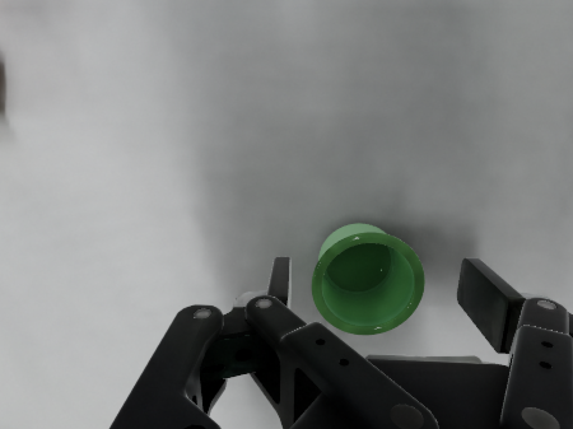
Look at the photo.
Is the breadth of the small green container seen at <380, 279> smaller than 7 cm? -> Yes.
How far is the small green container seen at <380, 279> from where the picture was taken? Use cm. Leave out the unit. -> 21.1
